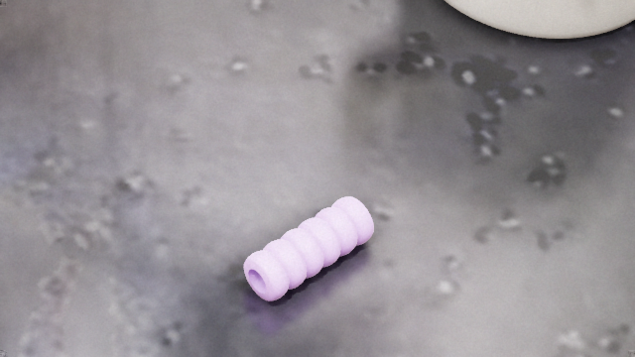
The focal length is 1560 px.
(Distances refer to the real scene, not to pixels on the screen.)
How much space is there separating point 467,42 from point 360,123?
0.051 metres

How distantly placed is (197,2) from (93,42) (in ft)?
0.122

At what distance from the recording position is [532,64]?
492mm

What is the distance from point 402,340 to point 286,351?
3.2 centimetres

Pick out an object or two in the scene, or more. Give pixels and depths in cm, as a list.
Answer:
- purple pen grip [294, 262]: 42.0 cm

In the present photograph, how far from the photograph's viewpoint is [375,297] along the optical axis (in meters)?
0.430

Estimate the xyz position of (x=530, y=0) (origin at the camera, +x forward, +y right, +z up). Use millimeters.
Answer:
(486, 66, 56)

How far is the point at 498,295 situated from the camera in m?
0.433

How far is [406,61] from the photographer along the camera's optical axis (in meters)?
0.490

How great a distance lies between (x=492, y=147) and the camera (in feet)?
1.538

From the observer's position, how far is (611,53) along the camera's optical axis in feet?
1.634

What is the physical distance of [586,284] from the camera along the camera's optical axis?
0.437m

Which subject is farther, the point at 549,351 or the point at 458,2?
the point at 458,2

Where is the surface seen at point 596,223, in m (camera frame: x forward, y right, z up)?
(0.452, 0.081, -0.013)

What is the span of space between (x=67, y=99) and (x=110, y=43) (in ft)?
0.089

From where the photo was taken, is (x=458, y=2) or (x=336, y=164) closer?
(x=336, y=164)

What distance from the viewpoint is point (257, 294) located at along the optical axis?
427 millimetres
